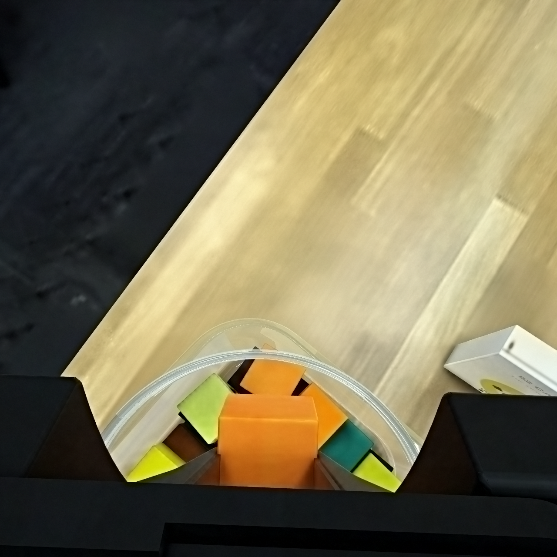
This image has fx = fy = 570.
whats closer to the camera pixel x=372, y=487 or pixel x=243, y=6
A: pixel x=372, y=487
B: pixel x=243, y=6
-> A
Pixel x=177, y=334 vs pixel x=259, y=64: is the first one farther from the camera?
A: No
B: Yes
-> A
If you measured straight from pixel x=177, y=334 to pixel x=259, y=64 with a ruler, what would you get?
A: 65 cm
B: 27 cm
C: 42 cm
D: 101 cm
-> D
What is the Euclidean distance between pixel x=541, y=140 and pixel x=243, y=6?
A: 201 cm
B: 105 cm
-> B
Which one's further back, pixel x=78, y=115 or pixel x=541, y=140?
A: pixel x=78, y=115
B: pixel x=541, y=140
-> A
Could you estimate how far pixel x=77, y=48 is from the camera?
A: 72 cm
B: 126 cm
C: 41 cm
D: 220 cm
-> B
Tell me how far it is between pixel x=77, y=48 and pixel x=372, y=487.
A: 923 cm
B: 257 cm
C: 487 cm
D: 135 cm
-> D
